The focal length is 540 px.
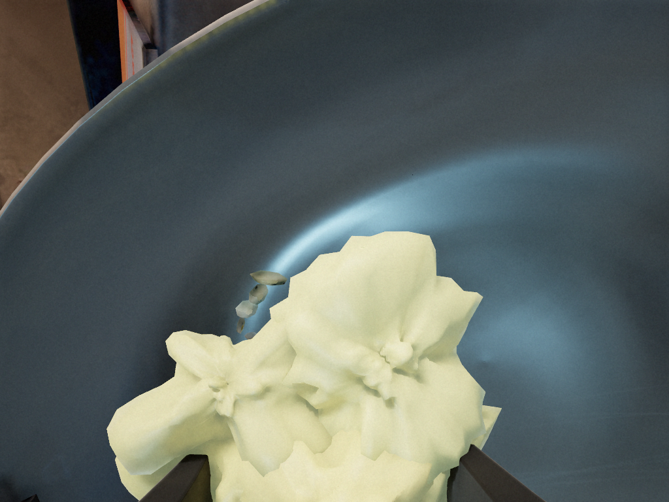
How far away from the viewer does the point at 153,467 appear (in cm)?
9.5

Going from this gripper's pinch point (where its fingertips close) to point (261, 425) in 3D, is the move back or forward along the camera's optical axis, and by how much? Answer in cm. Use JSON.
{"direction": "back", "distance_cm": 2.1}

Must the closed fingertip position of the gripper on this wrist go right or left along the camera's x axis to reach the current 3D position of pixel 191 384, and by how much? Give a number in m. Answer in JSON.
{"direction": "left", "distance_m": 0.024}

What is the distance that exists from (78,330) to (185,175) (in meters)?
0.06

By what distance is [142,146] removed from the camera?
0.409 feet

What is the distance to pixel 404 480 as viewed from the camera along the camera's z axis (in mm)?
86

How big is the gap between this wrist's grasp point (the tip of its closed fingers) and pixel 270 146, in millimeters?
87

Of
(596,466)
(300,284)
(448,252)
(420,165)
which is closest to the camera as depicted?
(300,284)

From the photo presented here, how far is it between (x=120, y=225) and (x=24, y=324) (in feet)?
0.12

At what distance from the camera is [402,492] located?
0.09 meters

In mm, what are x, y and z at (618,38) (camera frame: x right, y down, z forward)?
(68, -51, 129)

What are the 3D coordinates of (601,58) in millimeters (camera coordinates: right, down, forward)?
(68, -49, 137)

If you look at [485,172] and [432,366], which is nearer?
[432,366]

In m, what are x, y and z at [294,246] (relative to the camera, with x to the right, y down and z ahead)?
(-0.015, -0.002, 0.201)

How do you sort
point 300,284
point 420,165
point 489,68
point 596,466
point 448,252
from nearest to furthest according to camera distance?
point 300,284
point 489,68
point 420,165
point 448,252
point 596,466

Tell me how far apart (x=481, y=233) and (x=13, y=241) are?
0.503ft

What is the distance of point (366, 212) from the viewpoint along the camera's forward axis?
0.642 ft

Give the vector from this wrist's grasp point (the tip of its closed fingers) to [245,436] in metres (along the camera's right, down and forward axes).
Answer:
(-0.013, -0.012, -0.021)

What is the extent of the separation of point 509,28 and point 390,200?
0.256ft

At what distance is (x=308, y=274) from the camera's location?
88 millimetres

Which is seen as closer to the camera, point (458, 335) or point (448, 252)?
point (458, 335)

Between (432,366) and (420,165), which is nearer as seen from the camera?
(432,366)

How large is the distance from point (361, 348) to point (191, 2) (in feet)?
0.65

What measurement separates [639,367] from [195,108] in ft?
0.68

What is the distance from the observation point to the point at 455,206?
0.644 feet

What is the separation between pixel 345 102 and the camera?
0.15 meters

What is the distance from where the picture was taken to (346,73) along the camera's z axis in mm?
134
